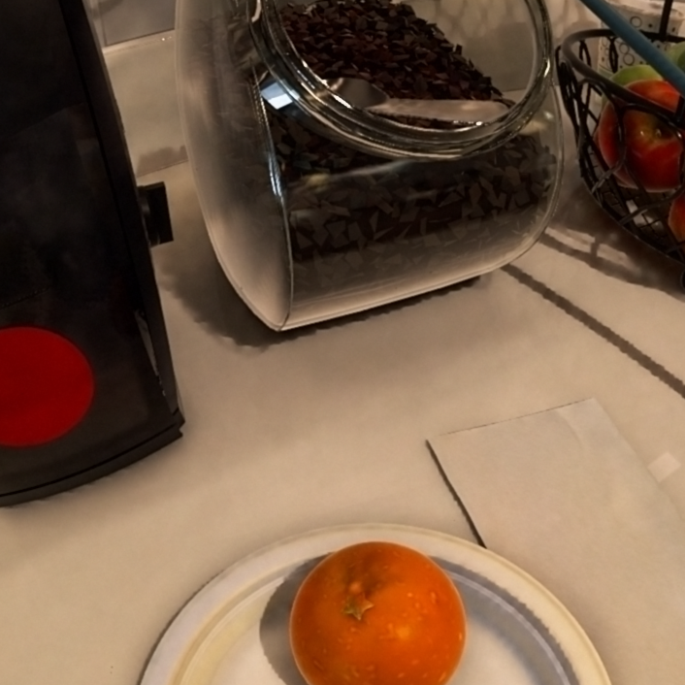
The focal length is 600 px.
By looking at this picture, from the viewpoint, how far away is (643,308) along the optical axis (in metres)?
0.30

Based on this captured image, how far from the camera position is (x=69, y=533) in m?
0.22

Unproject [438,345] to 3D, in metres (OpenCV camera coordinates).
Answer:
(0.046, 0.002, 0.287)

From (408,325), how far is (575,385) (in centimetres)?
8.8

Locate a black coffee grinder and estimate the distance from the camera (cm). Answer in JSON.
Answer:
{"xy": [29, 176], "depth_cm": 14.6}

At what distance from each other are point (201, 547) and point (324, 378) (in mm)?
97

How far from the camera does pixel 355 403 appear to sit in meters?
0.26

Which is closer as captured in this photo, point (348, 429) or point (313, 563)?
point (313, 563)

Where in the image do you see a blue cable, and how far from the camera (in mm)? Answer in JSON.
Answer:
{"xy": [662, 69], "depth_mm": 207}

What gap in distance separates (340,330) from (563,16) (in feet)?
1.53

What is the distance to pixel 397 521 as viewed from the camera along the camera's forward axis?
0.713ft

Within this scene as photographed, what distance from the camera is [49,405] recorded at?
7.40 inches

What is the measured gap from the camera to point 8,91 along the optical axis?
134 mm

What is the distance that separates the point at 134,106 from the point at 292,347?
0.25m

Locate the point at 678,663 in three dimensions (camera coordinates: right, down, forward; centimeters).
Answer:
(11.4, 11.0, 16.2)

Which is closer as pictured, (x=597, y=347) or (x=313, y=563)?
(x=313, y=563)

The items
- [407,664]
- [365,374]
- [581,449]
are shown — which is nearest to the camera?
[407,664]

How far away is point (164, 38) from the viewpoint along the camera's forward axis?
1.272 feet

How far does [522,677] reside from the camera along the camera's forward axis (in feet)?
0.55
